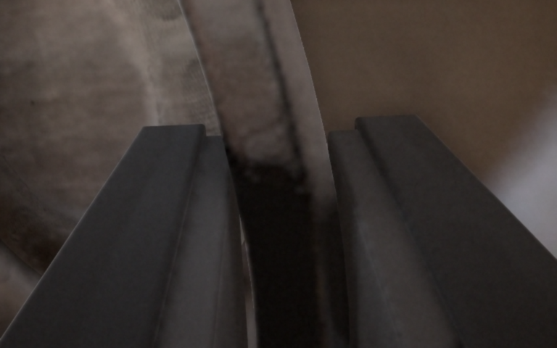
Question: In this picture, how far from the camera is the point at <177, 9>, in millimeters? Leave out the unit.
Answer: 110

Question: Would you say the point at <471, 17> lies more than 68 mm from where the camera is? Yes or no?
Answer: Yes.

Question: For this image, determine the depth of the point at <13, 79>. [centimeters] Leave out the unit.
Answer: 13.7

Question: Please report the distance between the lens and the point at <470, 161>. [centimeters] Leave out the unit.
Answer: 9.5

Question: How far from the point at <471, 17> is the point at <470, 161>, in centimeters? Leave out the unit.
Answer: 2.2

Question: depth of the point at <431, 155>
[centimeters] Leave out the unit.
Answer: 5.4

